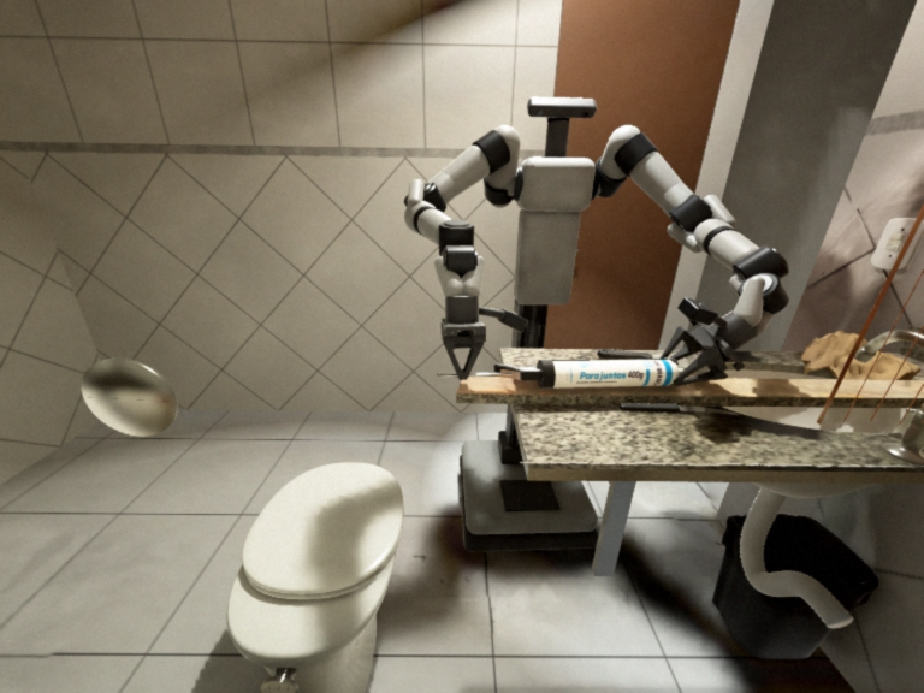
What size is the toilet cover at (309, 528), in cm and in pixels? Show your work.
Physical size ≈ 39.4 cm
Opposite edges: (250, 528), (400, 528)
Apparent size = 400 - 250 = 150 px
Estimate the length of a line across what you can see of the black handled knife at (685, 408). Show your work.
Physical size ≈ 18.5 cm
Opposite edges: (618, 406), (726, 410)
Apparent size = √((726 - 618)² + (410 - 406)²) = 108 px
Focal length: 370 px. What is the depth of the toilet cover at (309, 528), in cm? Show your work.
Depth = focal length · physical size / apparent size = 370 · 39.4 / 150 = 97.2 cm
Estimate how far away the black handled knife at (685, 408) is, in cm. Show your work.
Depth = focal length · physical size / apparent size = 370 · 18.5 / 108 = 63.4 cm
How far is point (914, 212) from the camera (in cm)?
89.2
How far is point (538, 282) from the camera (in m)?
1.13
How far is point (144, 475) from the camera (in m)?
1.74
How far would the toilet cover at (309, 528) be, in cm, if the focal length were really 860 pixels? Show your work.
Depth = focal length · physical size / apparent size = 860 · 39.4 / 150 = 225.9 cm
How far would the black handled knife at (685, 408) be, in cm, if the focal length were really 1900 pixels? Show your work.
Depth = focal length · physical size / apparent size = 1900 · 18.5 / 108 = 325.5 cm
